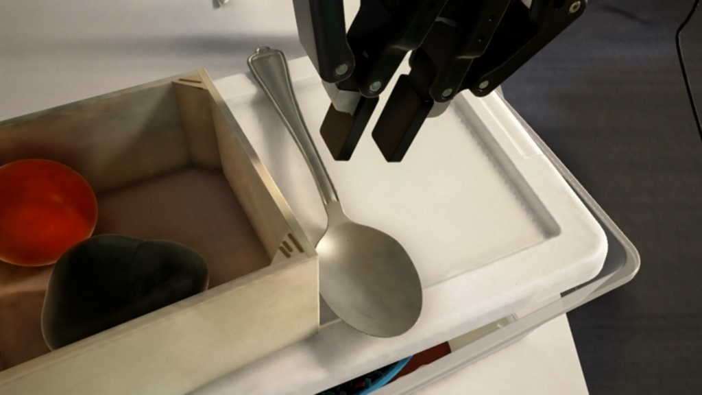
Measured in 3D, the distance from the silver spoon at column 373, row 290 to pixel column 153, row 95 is 5.7 in.
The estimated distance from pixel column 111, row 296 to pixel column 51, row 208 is 2.3 in.
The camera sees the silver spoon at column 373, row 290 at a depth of 10.9 in.
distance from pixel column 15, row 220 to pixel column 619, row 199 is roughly 73.8 in
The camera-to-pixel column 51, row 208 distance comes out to 9.8 in.
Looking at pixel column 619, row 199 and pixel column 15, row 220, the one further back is pixel column 619, row 199.
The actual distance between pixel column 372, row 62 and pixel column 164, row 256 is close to 4.5 in.
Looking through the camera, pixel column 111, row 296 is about 8.7 in away.
